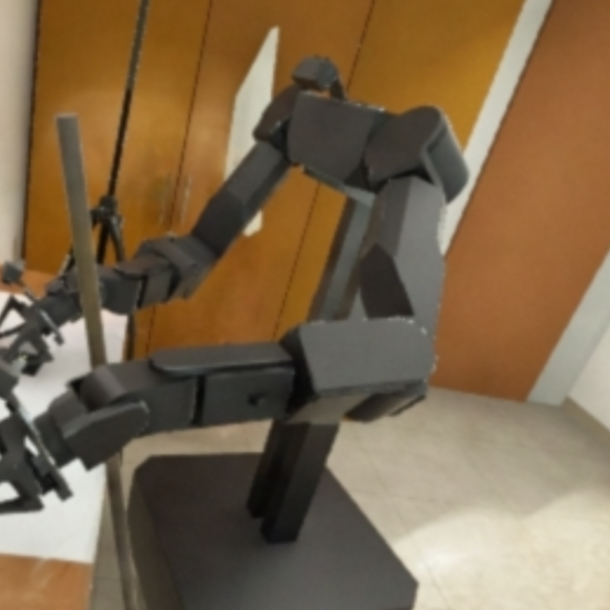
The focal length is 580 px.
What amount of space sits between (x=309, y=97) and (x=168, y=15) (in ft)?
3.303

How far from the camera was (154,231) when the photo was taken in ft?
6.846

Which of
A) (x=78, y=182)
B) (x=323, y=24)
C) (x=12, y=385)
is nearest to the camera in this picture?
(x=12, y=385)

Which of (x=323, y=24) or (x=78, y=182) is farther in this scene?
(x=323, y=24)

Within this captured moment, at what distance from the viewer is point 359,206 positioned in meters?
1.192

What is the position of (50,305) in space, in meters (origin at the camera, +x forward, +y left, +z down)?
(0.861, 0.401, 0.005)

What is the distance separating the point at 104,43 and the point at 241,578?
1.612 metres

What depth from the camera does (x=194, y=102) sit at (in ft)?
6.501

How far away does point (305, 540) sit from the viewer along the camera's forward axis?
1.390 meters

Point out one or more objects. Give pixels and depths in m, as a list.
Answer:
- black tripod stand (102, 213): 1.311 m

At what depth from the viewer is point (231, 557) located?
1.254 m

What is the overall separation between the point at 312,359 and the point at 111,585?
1.125 meters

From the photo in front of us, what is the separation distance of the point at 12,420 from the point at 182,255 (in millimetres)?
652

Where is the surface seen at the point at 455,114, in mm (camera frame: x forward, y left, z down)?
(2235, -479, -615)

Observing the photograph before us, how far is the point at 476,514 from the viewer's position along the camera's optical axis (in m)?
2.214

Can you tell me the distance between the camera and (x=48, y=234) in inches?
78.24

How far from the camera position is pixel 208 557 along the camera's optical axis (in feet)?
4.036
